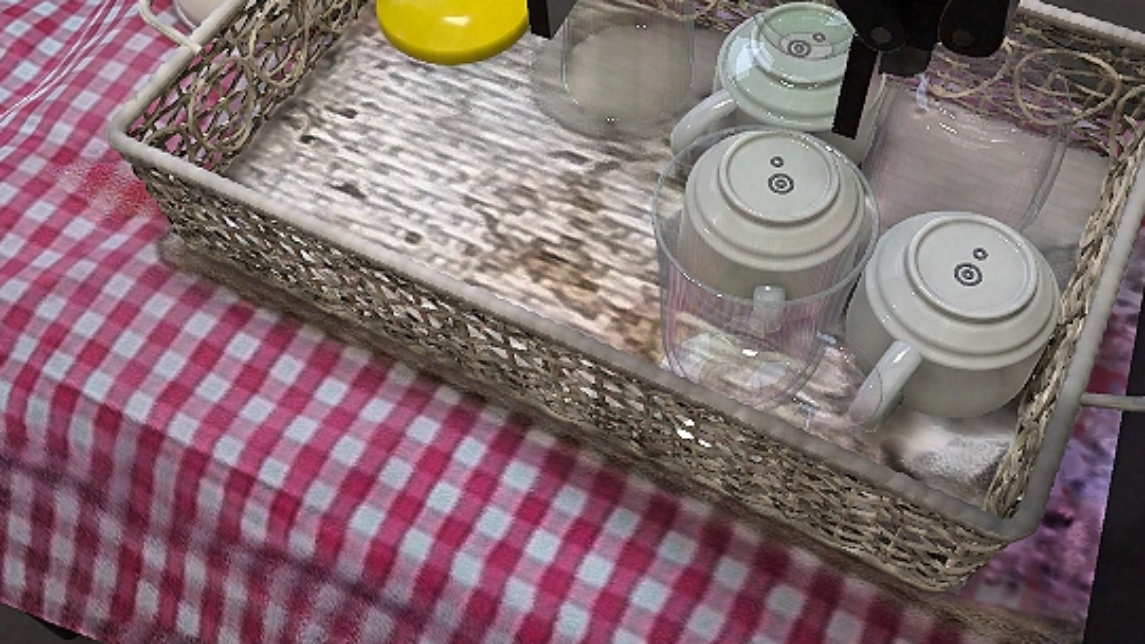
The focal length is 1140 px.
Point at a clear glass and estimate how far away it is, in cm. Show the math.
Pixel: (769, 215)
Endpoints: (660, 279), (856, 277)
Size in the image = √((856 - 660)² + (279 - 277)²) = 196 px
Physical size ≈ 6.6 cm
Depth = focal length × physical size / size in the image = 1140 × 6.6 / 196 = 38.4 cm
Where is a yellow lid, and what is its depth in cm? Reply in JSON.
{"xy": [449, 28], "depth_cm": 59.8}
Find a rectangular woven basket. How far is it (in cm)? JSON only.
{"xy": [494, 253], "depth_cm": 54.1}
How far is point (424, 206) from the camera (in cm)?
55.8
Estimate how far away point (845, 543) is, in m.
0.454
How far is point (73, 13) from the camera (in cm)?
70.4
